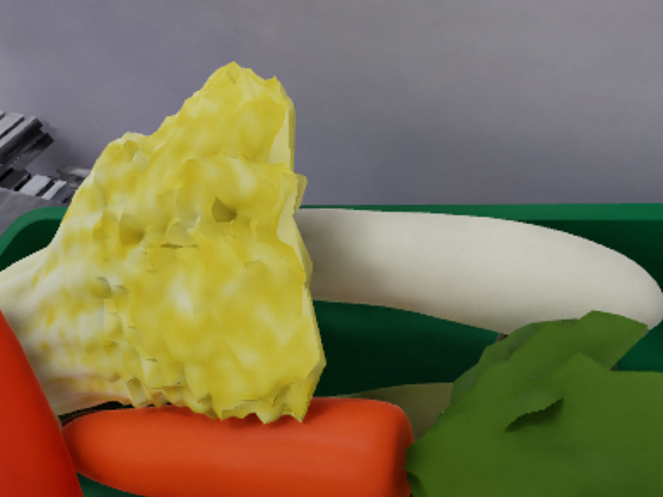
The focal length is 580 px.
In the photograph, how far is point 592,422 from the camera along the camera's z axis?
0.409 feet

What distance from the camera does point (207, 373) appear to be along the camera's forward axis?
18.1 centimetres

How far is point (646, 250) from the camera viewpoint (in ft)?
0.805

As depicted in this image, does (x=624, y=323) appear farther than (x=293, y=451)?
No

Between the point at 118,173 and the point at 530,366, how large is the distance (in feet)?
0.540

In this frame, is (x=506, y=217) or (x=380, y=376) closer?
(x=506, y=217)

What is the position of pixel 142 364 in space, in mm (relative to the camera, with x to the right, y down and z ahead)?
(-62, 39, 194)

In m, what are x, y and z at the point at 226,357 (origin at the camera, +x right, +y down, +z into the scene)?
(-0.032, 0.034, 0.179)

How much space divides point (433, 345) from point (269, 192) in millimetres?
137

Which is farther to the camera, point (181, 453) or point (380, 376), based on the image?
point (380, 376)

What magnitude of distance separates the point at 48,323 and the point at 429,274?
0.469ft

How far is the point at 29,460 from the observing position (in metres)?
0.197

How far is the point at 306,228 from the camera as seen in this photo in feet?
0.750

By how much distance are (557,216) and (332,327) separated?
13.1 cm

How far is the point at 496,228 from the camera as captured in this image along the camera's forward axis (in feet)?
0.694

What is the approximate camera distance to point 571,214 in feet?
0.806

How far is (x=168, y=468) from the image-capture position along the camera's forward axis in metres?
0.189
